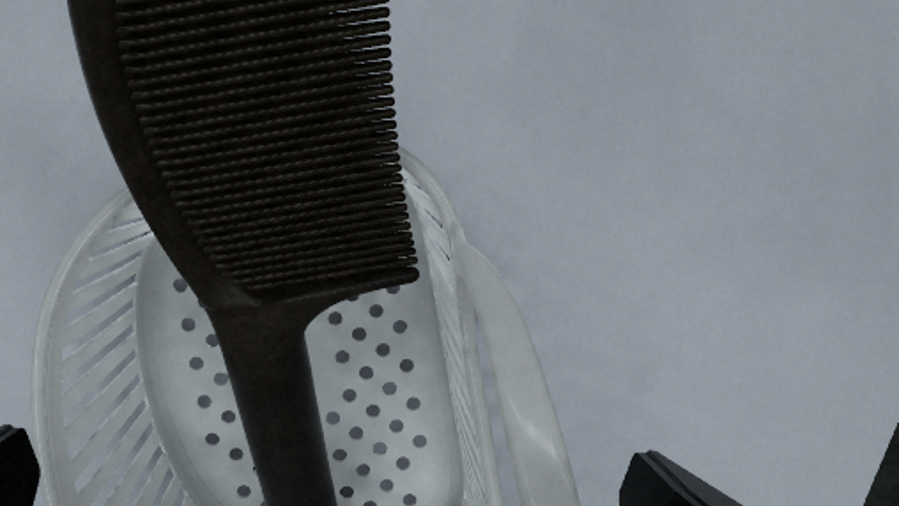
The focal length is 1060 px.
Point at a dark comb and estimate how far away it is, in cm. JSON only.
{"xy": [269, 188], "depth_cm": 19.6}
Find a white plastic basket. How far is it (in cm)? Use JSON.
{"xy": [436, 377], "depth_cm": 30.3}
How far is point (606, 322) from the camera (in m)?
0.303
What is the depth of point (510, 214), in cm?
29.7
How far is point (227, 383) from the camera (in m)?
0.302
